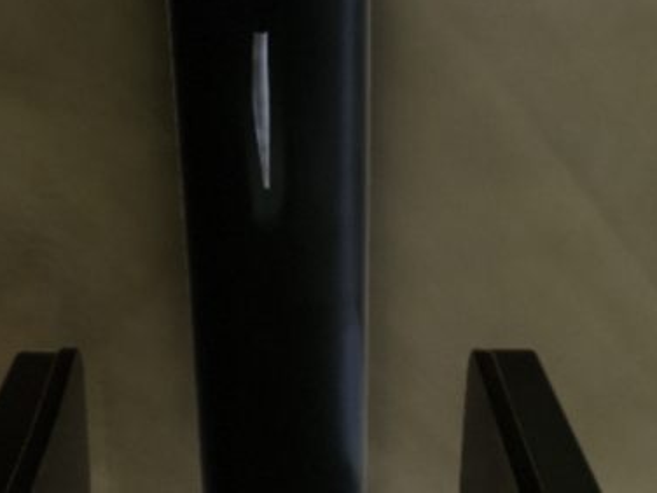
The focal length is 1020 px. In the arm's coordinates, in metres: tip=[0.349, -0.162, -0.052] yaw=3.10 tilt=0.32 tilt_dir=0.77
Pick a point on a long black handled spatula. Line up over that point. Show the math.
Long black handled spatula: at (233, 70)
Going straight down, the gripper lands at: (323, 259)
Error right in the picture ≈ -0.013 m
Error up in the picture ≈ 0.026 m
Picture right, in the arm's axes = (cos(yaw), sin(yaw)) = (cos(3.10), sin(3.10)) = (-0.999, 0.042)
Picture up, in the arm's axes = (-sin(yaw), cos(yaw)) = (-0.042, -0.999)
Move = error right · picture right + error up · picture up = -0.013 · (-0.999, 0.042) + 0.026 · (-0.042, -0.999) = (0.012, -0.027) m
Goal = tip + move = (0.349, -0.162) + (0.012, -0.027) = (0.361, -0.189) m
Distance to move = √(0.012² + (-0.027)²) = 0.030 m
Lined up already (within 0.02 m)? 0.030 ≥ 0.02, so no
